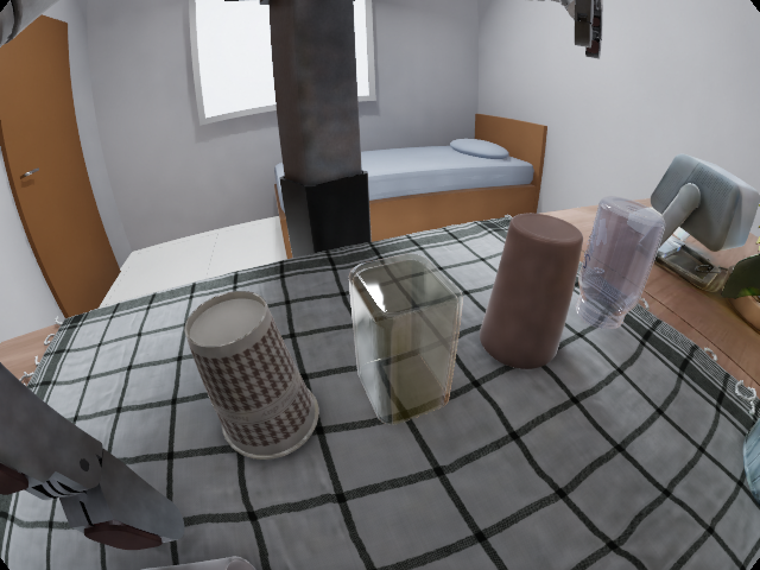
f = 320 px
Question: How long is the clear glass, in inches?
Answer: 4.3

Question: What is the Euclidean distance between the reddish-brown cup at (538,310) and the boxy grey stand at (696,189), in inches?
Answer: 14.9

